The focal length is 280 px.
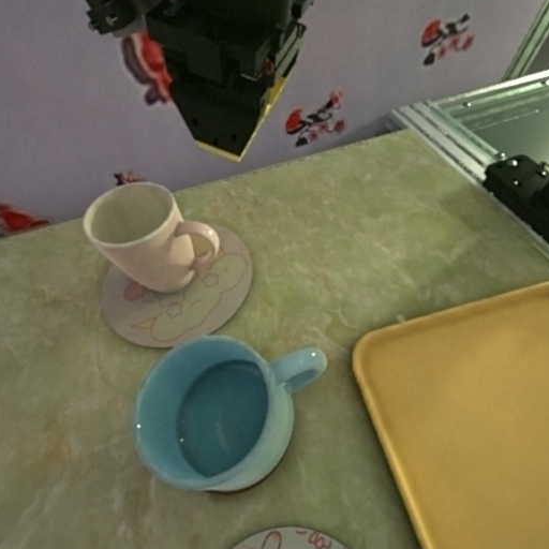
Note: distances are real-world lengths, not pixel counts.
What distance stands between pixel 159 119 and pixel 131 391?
0.353m

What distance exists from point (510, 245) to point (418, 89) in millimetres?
347

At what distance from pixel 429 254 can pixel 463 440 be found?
7.97 inches

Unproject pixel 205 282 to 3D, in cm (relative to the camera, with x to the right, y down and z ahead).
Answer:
(-8.0, 1.1, 33.7)

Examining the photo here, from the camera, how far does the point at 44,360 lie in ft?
0.989

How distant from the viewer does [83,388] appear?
28.2 centimetres

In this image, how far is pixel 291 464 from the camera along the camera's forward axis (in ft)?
0.764

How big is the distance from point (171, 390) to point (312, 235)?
0.245m

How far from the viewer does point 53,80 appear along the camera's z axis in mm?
338

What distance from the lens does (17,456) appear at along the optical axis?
25.4cm

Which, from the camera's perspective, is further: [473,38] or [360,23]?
[473,38]

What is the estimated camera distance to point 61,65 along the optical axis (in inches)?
13.01

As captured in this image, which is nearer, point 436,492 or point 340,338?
point 436,492

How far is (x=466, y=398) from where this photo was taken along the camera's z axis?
0.246 metres

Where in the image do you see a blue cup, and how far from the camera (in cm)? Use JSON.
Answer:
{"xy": [202, 397], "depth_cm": 25.2}

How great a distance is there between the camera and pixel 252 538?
0.206m

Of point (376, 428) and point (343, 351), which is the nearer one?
point (376, 428)

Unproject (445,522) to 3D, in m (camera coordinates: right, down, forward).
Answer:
(0.131, 0.189, 0.201)

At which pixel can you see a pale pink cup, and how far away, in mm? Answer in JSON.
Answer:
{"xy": [132, 220], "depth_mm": 308}
